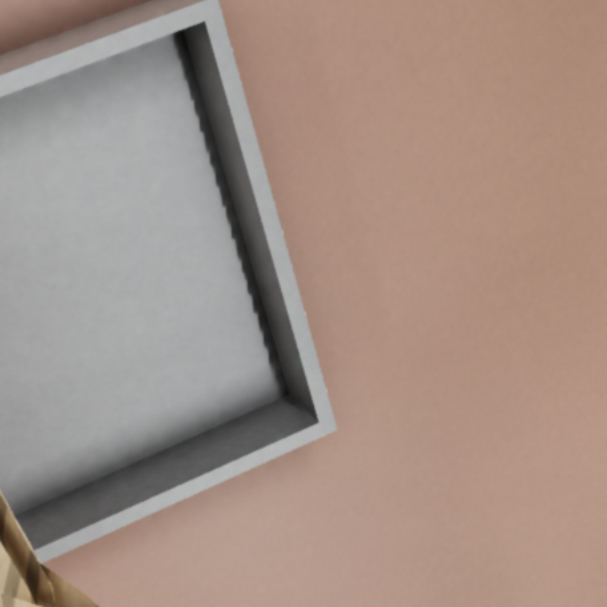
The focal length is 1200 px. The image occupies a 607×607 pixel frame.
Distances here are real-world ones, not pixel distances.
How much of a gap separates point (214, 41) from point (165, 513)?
0.781 ft

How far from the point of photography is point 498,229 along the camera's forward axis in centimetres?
61.9

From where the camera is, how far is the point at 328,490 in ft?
2.060

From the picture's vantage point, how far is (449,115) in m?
0.586

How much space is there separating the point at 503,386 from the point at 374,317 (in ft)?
0.304

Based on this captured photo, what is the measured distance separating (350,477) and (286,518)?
0.131ft

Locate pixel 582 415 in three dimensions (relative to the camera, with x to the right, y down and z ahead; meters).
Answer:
(0.153, 0.062, 0.681)

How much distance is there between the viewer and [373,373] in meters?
0.616

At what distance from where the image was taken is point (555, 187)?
2.050ft

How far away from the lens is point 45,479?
0.555 meters

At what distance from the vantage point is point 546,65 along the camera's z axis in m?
0.600

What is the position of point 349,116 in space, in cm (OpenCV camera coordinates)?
(2.1, -8.7, 56.5)

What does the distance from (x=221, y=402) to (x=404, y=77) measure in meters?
0.176

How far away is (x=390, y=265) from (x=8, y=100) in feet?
0.682

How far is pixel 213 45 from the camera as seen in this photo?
48.5 cm

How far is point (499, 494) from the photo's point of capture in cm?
67.5

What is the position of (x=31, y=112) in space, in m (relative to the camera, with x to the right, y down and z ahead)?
(-0.115, -0.081, 0.498)
